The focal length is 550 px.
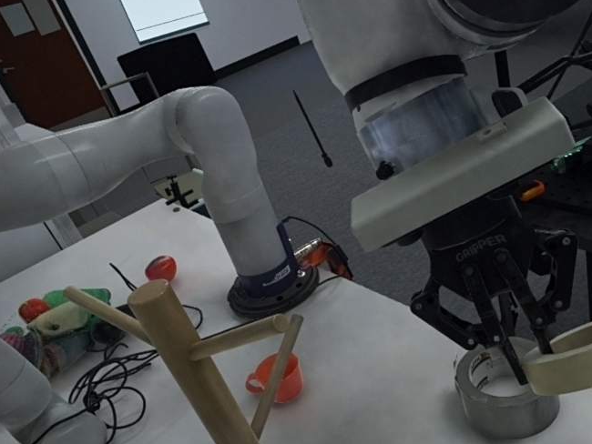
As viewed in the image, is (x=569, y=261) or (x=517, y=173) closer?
(x=517, y=173)

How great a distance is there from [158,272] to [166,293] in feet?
2.667

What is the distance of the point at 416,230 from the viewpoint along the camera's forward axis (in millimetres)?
327

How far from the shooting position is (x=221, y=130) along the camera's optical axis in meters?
0.777

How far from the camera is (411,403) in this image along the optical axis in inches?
24.19

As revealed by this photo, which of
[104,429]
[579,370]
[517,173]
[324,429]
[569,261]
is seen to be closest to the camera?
[517,173]

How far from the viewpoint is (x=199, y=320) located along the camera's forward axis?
942 millimetres

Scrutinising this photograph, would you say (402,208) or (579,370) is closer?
(402,208)

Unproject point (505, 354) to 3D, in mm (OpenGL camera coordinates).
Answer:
(159, -101, -397)

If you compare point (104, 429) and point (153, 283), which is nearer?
point (153, 283)

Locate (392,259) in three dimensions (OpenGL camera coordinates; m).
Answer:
(0.414, -0.162, -2.299)

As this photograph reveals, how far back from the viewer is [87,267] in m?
1.321

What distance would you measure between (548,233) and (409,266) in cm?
186.1

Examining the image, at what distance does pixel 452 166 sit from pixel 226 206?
54.8cm

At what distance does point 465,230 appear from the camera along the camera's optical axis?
36.7cm

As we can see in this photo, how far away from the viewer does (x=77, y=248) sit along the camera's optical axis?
57.14 inches

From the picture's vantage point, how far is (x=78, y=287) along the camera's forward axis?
4.058 ft

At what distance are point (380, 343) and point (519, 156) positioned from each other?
478mm

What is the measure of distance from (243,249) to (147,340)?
538mm

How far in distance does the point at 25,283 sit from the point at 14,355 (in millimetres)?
756

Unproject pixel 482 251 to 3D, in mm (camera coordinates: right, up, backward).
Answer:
(137, -22, -391)

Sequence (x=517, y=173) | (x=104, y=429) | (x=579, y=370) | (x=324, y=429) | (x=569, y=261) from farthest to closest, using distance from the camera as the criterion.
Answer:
1. (x=104, y=429)
2. (x=324, y=429)
3. (x=569, y=261)
4. (x=579, y=370)
5. (x=517, y=173)

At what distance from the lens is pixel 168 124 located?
79.3cm
